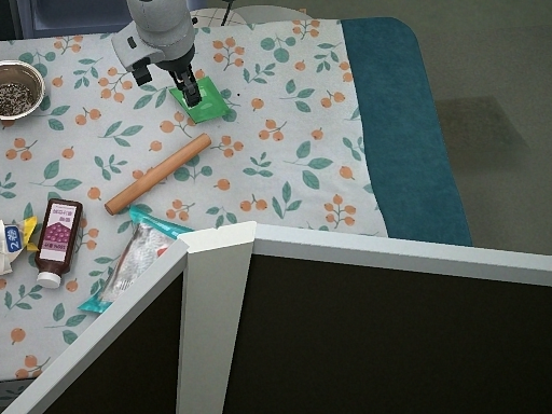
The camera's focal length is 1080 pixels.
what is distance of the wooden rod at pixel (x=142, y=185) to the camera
1.99 metres.

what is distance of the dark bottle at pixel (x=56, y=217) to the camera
1.93 metres.

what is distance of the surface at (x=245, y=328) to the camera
1.03 metres.

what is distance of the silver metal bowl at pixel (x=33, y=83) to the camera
2.07 metres.

